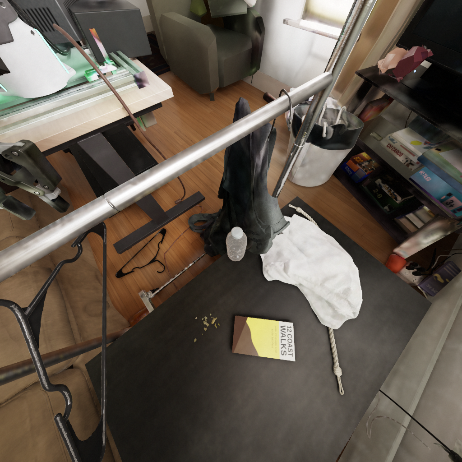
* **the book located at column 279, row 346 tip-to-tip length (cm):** 17.2
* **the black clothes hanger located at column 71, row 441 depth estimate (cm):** 19.3
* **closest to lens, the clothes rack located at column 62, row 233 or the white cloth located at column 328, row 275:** clothes rack
